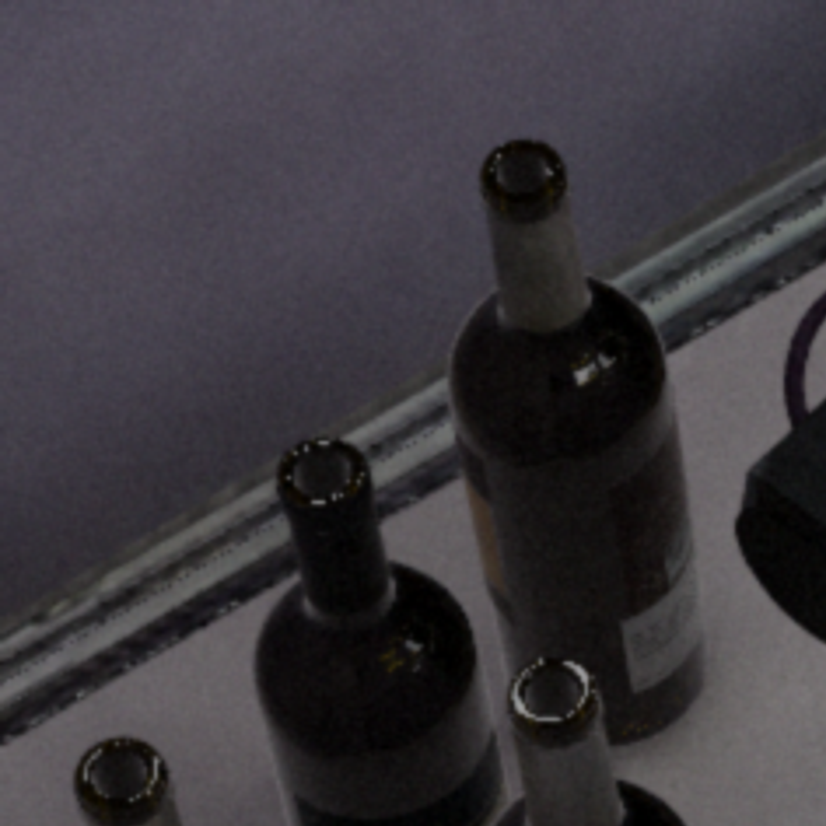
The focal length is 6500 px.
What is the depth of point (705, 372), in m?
2.40
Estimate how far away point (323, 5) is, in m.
2.29
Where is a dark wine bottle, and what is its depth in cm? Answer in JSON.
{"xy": [614, 526], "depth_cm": 219.6}
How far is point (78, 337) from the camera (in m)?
2.33
